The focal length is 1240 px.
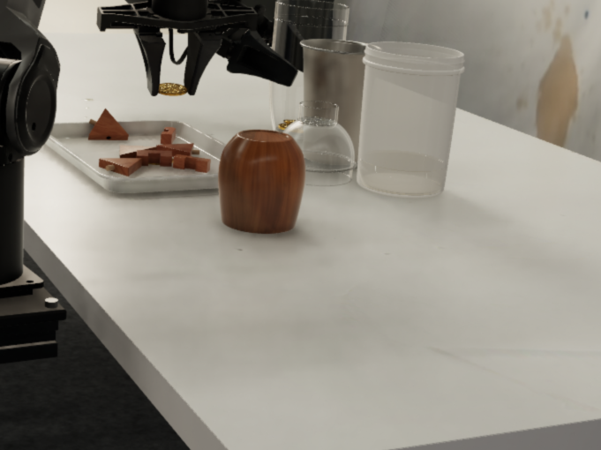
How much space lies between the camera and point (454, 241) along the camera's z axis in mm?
1101

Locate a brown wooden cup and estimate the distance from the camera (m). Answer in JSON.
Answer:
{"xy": [252, 188], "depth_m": 1.053}

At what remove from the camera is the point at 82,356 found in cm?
261.9

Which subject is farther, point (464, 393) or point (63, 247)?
point (63, 247)

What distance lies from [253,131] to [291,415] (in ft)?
1.363

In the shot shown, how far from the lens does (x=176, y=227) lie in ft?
3.513

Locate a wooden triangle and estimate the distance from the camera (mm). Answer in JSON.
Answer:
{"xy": [105, 129], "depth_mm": 1345}

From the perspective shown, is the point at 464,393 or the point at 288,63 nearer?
the point at 464,393

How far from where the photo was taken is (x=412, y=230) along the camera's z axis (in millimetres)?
1122

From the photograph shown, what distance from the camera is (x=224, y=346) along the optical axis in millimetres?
823

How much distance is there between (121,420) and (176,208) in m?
1.297

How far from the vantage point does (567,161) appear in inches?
57.04

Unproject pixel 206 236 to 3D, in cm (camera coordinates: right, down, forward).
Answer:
(-7.9, 1.0, 105.2)

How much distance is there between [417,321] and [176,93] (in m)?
0.500

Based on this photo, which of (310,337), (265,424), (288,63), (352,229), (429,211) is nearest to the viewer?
(265,424)

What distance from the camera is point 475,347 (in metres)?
0.860

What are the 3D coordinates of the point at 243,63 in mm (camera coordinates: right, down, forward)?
(-65, -183, 1413)

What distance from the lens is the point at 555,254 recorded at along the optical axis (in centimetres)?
108.8

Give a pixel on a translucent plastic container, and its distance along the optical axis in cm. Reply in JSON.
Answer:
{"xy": [409, 168], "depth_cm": 121.4}

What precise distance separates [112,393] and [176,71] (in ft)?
2.848
